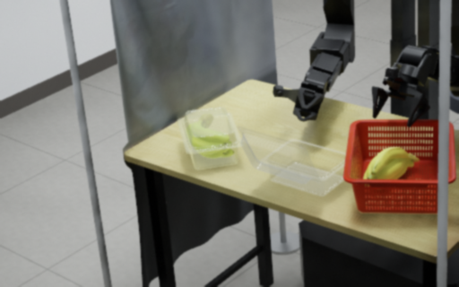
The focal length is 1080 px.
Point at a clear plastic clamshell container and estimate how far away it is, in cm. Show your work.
Position in the image: (199, 138)
Opposite edges: (182, 142), (238, 133)
Apparent span = √((238 − 182)² + (142 − 133)²) = 57 px
Real span ≈ 15.5 cm
Depth = focal length × real span / apparent span = 1080 × 15.5 / 57 = 293.7 cm
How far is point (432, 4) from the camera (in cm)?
317.5
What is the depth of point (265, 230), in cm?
361.7
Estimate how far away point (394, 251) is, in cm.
341.6
